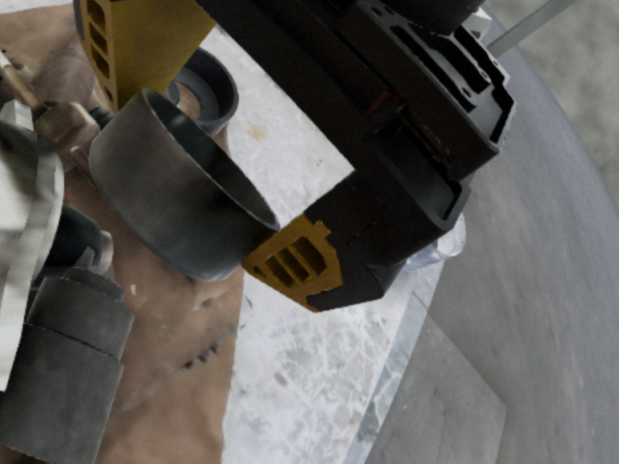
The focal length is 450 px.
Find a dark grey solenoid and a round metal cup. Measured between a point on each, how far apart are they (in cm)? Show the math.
Dark grey solenoid: at (30, 418), depth ≈ 13.8 cm
Round metal cup: at (195, 227), depth ≈ 12.4 cm
Offset in the image plane ≈ 9.6 cm
Depth offset = 13.8 - 12.4 = 1.4 cm
Total distance = √(offset in the image plane² + depth offset²) = √(9.6² + 1.4²) = 9.7 cm
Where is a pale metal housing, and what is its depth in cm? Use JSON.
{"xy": [23, 230], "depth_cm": 13.8}
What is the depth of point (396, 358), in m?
1.024
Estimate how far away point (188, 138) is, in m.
0.180
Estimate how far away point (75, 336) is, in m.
0.159
